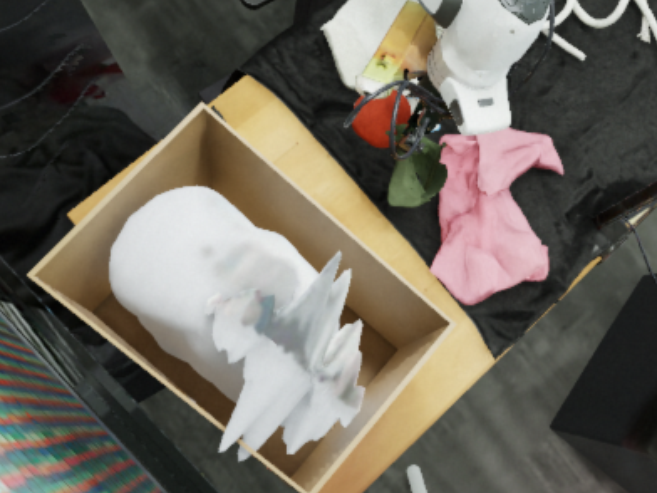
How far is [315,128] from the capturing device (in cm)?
134.7

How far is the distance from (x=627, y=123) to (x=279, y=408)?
82.4 cm

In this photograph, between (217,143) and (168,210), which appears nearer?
(168,210)

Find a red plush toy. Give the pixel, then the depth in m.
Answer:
(424, 163), 1.234 m

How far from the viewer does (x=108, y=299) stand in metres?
1.26

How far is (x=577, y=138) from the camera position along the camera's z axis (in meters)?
1.39

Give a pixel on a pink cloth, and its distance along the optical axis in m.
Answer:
[476,186], 1.317 m

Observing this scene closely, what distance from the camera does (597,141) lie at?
140.1cm

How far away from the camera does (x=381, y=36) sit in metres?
1.36

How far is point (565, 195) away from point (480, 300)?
0.775 feet

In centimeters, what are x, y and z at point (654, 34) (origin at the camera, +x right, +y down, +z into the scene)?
(55.3, -36.1, 143.8)

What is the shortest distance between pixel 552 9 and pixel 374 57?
214 millimetres

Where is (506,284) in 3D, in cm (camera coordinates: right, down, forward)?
(27.0, 5.7, 129.2)

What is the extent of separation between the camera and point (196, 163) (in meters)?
1.15

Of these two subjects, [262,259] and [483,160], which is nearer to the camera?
[262,259]

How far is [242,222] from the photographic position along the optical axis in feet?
3.25

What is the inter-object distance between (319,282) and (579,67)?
737 millimetres

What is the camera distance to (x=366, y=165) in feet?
4.41

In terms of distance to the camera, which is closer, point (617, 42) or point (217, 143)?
point (217, 143)
